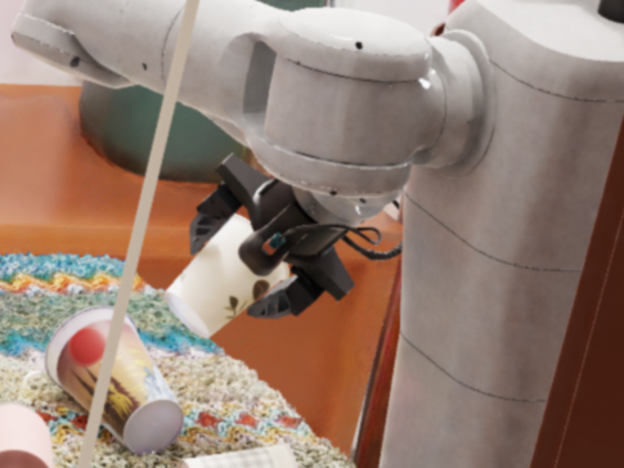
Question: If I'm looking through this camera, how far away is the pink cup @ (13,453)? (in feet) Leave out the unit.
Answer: 13.6

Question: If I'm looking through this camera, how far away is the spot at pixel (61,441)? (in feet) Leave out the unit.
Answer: 14.3

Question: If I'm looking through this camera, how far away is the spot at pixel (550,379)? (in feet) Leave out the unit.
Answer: 12.9

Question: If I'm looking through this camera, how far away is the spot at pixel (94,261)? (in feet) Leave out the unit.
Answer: 15.7

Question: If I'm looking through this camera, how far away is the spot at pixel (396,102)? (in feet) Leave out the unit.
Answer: 12.5

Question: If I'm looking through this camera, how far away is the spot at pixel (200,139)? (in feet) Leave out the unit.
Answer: 19.5

